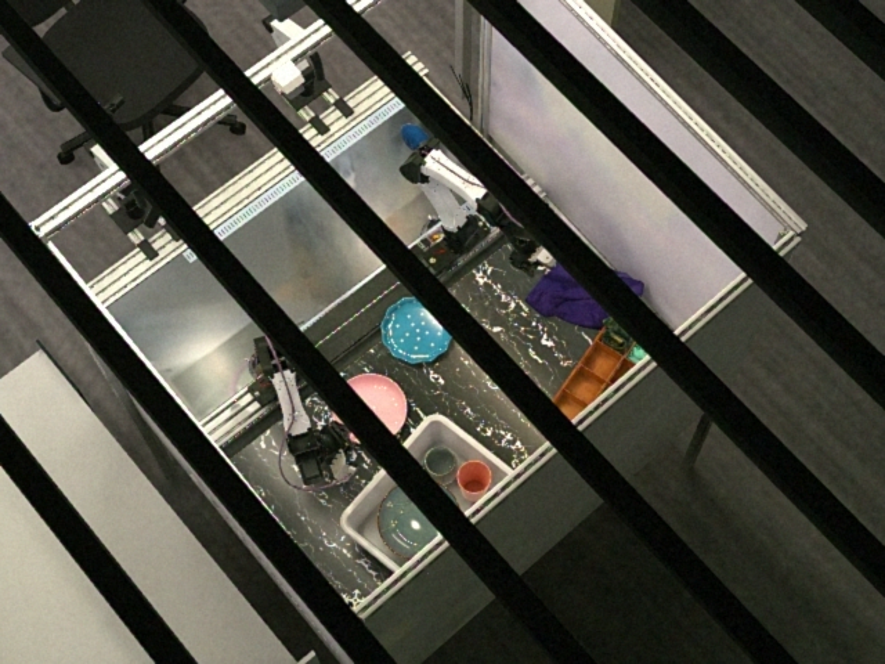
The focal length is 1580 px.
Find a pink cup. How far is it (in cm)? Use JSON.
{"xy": [477, 486], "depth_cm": 415.5}
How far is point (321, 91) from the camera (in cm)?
459.8
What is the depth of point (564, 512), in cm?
389.4
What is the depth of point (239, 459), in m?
4.194
